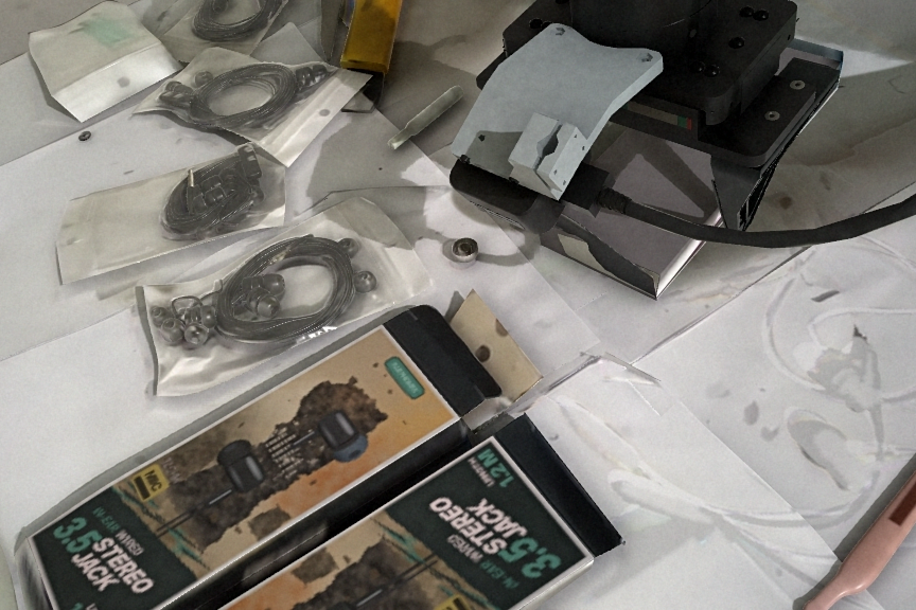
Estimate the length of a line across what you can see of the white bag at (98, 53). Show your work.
Physical span ~ 8.2 cm
Endpoints: (45, 82), (146, 28)
Apparent span = sqrt((146 - 45)**2 + (82 - 28)**2) = 115 px
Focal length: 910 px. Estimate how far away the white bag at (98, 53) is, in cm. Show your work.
Distance = focal length * physical span / apparent span = 910 * 8.2 / 115 = 64.9 cm
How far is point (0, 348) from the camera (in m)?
0.491
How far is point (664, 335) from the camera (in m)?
0.420
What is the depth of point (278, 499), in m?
0.380
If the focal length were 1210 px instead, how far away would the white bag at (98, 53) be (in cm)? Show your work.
Distance = focal length * physical span / apparent span = 1210 * 8.2 / 115 = 86.3 cm
